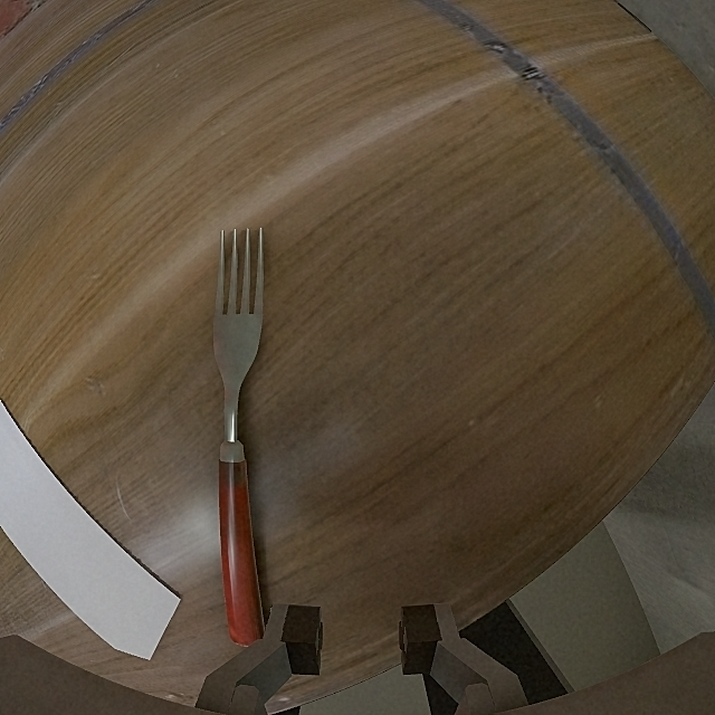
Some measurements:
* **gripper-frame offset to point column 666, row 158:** right: 20.2 cm, up: 20.2 cm and forward: 9.1 cm
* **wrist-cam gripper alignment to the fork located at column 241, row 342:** left: 4.9 cm and up: 8.0 cm
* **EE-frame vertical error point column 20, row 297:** up: 10.8 cm
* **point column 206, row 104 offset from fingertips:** left: 8.5 cm, up: 21.1 cm and forward: 9.5 cm
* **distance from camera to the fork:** 14.7 cm
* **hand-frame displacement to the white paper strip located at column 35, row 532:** left: 19.3 cm, down: 2.9 cm and forward: 4.2 cm
